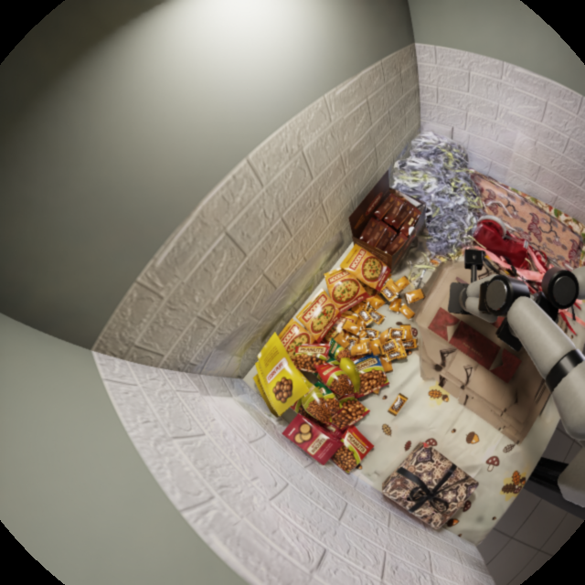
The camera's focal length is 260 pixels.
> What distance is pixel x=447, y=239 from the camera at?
Depth: 65.5 cm.
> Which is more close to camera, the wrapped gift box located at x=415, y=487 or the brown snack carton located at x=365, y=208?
The wrapped gift box is nearer the lens.
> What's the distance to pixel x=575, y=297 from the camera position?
Maybe 22.3 cm.
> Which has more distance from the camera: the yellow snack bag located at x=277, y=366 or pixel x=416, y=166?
Pixel x=416, y=166 is the farther one.
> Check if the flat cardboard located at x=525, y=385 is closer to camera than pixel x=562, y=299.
Nope
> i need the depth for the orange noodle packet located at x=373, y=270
Approximately 65.2 cm.
